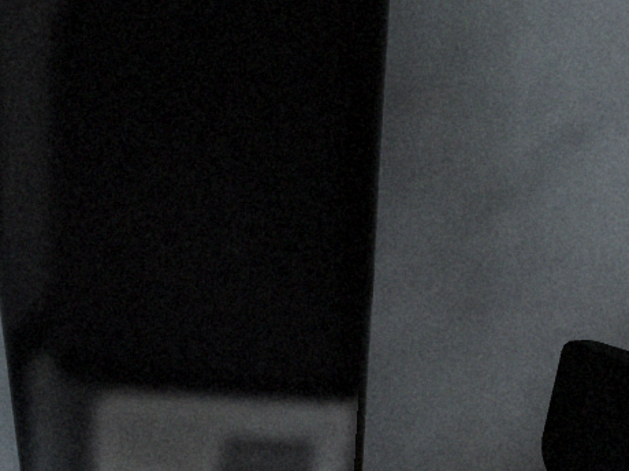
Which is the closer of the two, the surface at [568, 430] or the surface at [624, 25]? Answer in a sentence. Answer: It's the surface at [568, 430].
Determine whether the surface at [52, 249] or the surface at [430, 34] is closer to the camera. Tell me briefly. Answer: Looks like the surface at [52, 249].
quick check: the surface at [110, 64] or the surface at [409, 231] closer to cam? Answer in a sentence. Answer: I'd say the surface at [110, 64].
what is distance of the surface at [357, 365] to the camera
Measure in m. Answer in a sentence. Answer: That's 0.086m.
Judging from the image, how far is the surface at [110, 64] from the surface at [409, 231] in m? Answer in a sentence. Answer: I get 0.076m.
